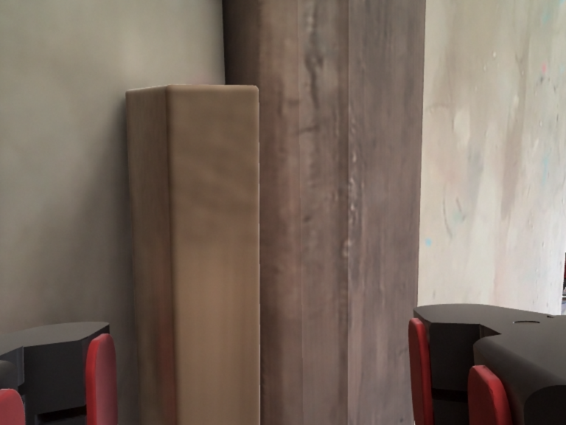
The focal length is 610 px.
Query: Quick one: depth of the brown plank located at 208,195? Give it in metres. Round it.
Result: About 0.17 metres from the camera.
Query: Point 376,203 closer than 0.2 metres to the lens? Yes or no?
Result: no
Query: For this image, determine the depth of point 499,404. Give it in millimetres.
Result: I'd estimate 97 millimetres.
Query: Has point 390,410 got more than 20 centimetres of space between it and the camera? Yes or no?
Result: yes
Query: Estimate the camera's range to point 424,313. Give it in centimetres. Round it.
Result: Close to 19 centimetres.
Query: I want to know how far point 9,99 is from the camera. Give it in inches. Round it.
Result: Looks like 8 inches.
